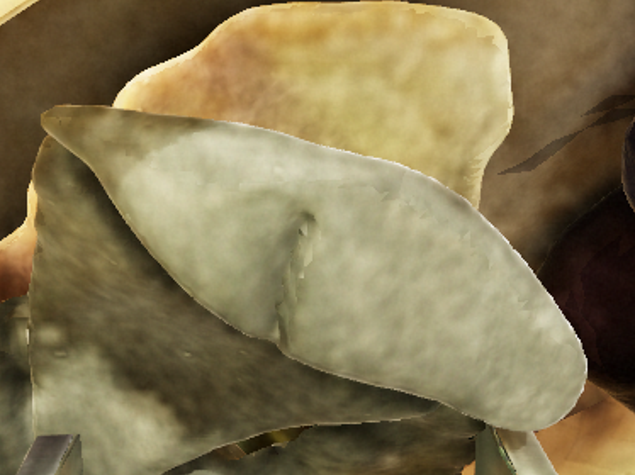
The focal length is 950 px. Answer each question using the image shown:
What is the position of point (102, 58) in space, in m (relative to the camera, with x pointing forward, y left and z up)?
(0.207, 0.047, 0.039)

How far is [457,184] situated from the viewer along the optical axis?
195mm

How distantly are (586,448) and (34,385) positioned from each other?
36.0 cm

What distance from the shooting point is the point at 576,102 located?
0.797 ft

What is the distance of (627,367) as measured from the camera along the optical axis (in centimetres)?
30.1

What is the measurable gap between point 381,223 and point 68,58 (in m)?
0.125

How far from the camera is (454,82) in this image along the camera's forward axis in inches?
7.33

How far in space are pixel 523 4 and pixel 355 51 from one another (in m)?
0.059

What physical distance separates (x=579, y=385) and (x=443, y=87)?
7.3 cm

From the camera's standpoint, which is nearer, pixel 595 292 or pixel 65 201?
pixel 65 201

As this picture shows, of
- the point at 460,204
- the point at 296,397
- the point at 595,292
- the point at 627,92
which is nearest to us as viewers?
the point at 460,204

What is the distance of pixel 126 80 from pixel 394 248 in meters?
0.121

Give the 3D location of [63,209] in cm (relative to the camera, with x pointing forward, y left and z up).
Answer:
(11.7, 3.1, 0.3)

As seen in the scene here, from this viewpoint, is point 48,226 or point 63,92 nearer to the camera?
point 48,226

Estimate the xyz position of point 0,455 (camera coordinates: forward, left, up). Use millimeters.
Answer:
(156, 52, -36)

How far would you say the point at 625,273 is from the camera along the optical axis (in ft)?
0.948

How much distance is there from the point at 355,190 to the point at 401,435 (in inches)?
2.96

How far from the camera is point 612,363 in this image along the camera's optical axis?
30.2cm

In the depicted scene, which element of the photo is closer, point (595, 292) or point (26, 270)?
point (26, 270)

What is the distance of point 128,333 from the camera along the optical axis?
141 mm

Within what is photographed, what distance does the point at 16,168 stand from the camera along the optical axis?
0.707ft

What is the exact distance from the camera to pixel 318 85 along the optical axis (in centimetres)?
18.8

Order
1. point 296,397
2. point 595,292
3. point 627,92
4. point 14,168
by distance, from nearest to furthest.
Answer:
point 296,397
point 14,168
point 627,92
point 595,292
